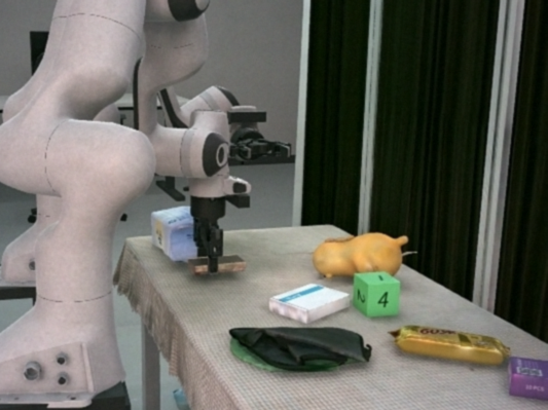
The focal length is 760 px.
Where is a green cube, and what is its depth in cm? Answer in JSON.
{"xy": [368, 298], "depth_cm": 142.3}
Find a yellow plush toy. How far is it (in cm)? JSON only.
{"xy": [357, 259], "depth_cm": 159.8}
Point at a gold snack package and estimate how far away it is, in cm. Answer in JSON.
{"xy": [496, 352], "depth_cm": 121.6}
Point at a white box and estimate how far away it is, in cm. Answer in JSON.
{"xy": [312, 297], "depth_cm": 146.2}
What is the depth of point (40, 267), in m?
1.06
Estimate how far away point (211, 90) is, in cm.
185.8
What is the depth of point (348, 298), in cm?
148.1
